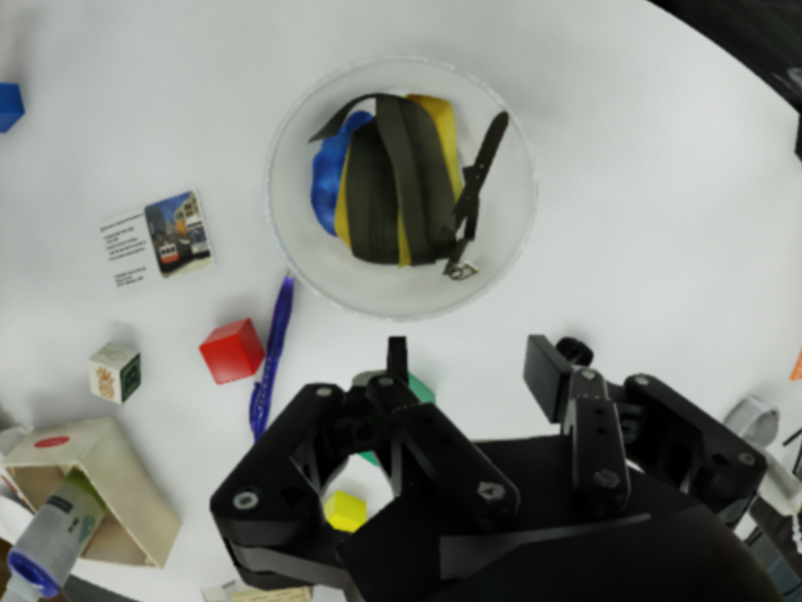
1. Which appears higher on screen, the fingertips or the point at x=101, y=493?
The fingertips.
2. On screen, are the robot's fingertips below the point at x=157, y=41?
Yes.
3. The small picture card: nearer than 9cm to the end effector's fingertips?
No.
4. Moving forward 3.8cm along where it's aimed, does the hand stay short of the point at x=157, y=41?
Yes.
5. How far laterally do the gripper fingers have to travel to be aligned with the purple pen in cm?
left by 11.5
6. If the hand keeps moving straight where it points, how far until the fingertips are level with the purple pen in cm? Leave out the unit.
7.9
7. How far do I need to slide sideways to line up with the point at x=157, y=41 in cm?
left by 18.1
